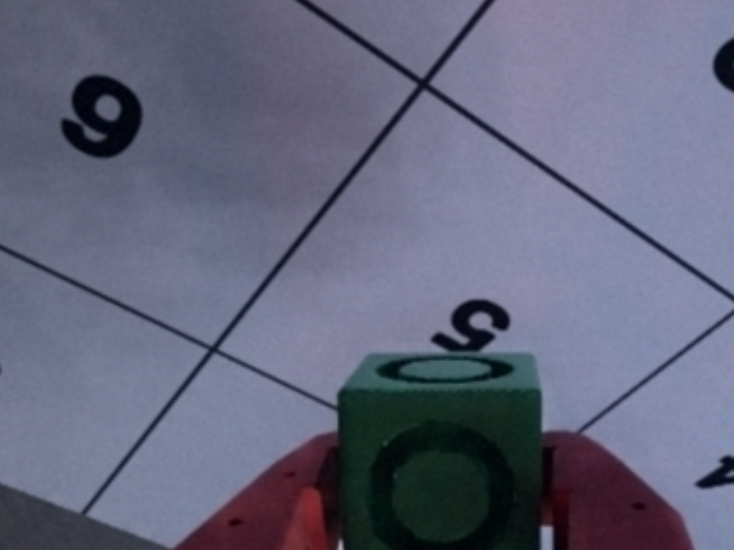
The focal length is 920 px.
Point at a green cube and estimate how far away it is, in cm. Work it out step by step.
Pixel: (475, 498)
Edge pixels: (339, 474), (541, 474)
Apparent size = 541 − 339 = 202 px
True size ≈ 2.2 cm
Distance from the camera = focal length × true size ÷ apparent size = 920 × 2.2 ÷ 202 = 10.0 cm
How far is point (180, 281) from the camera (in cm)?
13.8
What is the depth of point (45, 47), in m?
0.112
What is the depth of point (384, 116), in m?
0.118
